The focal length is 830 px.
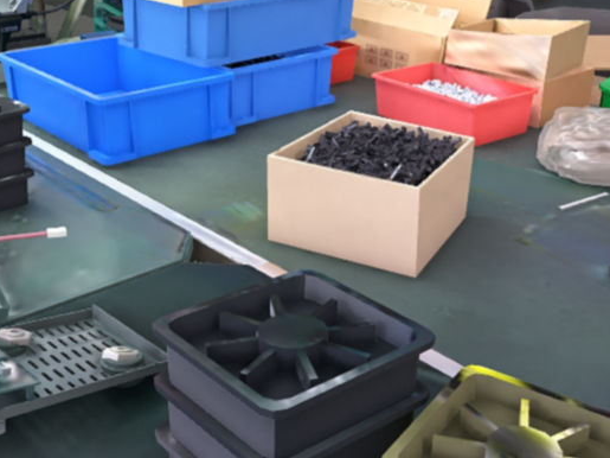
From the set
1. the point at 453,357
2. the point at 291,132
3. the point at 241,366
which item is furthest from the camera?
the point at 291,132

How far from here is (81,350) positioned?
60.1cm

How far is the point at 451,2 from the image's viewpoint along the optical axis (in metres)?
1.356

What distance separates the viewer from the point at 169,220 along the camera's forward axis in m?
0.865

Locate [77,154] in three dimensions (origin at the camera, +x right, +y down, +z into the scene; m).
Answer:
(-0.285, -0.093, 1.041)

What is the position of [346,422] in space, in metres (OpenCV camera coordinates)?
(0.022, 0.102, 0.443)

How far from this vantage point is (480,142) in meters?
1.086

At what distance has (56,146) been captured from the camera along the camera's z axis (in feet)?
3.506

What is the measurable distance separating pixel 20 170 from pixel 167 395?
0.478 meters

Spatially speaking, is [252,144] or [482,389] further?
[252,144]

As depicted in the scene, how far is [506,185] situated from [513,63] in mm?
262

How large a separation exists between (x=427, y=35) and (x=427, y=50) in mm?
23

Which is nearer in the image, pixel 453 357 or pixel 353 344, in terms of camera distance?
pixel 353 344

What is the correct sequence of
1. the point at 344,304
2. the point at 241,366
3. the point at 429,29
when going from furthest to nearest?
the point at 429,29 > the point at 344,304 > the point at 241,366

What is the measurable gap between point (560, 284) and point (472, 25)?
608 millimetres

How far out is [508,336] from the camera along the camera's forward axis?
668mm

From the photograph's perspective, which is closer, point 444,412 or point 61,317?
point 444,412

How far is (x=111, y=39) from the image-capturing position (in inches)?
49.95

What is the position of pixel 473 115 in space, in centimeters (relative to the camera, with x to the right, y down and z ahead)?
(21.3, -14.4, 105.7)

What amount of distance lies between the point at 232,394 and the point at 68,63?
932 millimetres

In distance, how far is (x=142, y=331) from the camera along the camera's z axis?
25.95 inches

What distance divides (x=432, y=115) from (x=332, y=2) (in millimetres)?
250

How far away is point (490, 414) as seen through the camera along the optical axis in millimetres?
476
